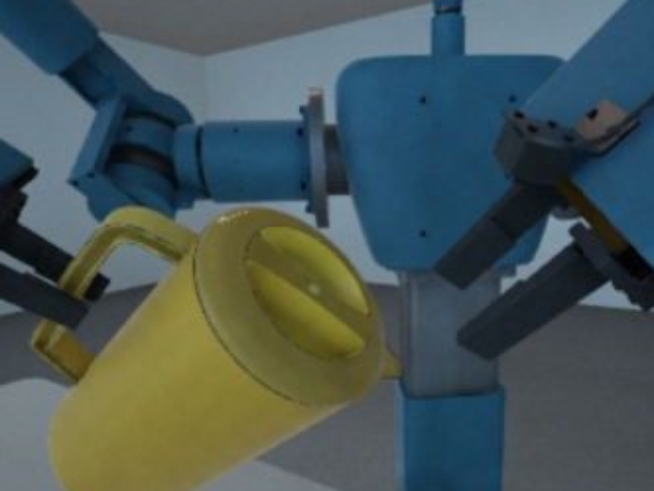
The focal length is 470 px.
Estimate depth: the yellow jug lid at [316, 359]. (in meters) Answer in JSON.

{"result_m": 0.266}

the depth at pixel [414, 470]? (in meters) Answer in JSON.

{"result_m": 0.610}

Distance of pixel [121, 420] from the lens? (in meters) Answer in JSON.

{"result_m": 0.314}

